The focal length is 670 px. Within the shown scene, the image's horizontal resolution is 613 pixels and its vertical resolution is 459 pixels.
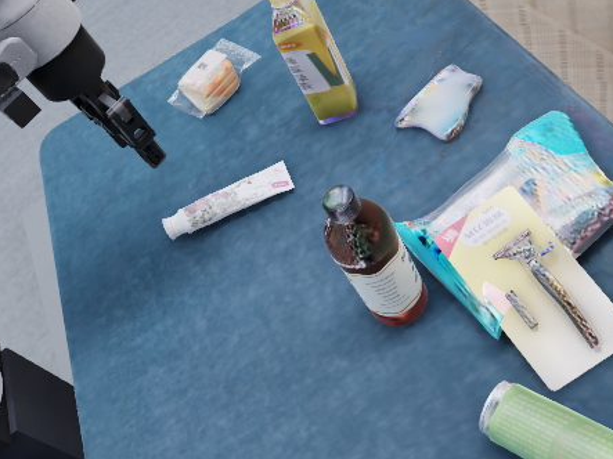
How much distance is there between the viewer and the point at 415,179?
80.9 centimetres

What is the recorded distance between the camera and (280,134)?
951mm

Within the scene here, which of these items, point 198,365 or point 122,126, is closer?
point 122,126

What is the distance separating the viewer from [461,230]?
0.671 m

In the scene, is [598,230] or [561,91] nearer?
[598,230]

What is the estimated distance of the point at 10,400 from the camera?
2.858ft

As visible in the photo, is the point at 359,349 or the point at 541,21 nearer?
the point at 359,349

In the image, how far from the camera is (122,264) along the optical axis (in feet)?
3.051

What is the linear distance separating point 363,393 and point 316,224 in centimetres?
23.4

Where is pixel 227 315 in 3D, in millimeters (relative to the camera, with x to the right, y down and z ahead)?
(-95, 104, 806)

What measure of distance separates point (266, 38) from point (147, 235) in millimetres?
389

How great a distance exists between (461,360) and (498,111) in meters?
0.322

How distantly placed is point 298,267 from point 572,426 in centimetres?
36.6

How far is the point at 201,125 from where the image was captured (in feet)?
3.399

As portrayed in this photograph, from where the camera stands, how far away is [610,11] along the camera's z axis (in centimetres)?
119.4

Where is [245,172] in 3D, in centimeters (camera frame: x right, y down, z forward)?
(-8.5, -8.0, 93.6)

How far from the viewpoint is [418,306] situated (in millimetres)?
690

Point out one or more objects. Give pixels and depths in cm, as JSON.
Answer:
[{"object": "yellow razor card pack", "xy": [501, 241], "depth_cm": 65.8}, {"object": "bread", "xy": [205, 82], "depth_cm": 100.2}, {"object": "teal plastic pack", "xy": [574, 191], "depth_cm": 65.6}, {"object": "dark bottle", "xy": [400, 300], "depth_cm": 66.6}, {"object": "white tube", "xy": [205, 208], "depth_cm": 87.8}, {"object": "green can", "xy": [509, 418], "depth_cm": 55.7}]
